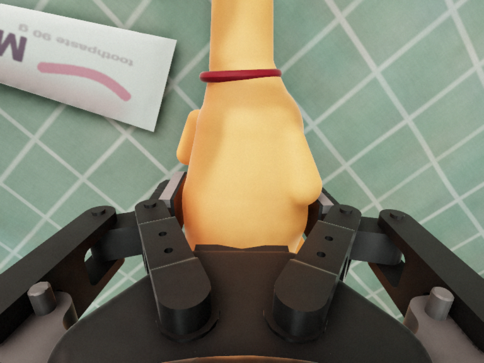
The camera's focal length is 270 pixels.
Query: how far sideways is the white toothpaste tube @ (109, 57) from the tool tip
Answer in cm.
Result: 7.3 to the left
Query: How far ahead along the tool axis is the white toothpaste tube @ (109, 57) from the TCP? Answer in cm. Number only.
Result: 2.5
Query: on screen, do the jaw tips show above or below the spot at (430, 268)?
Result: above
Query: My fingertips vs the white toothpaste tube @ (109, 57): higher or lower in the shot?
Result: lower
